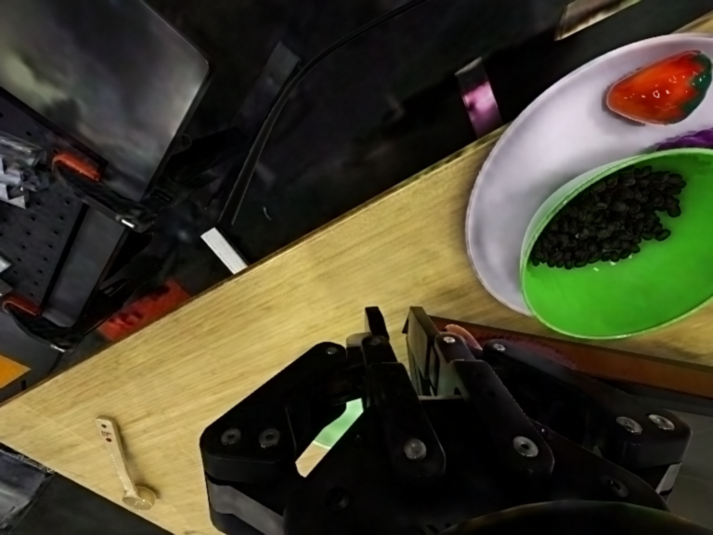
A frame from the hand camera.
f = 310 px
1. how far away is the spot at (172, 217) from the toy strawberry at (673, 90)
~140.5 cm
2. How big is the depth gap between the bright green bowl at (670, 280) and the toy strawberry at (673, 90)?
Around 6.2 cm deeper.
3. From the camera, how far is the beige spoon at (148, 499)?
I'd estimate 62.7 cm.
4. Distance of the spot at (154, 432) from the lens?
Close to 53.5 cm.
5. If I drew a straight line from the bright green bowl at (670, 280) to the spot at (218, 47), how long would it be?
Estimated: 117.3 cm.
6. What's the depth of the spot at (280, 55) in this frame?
82.9 cm from the camera.
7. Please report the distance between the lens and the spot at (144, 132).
That's 30.9 cm.
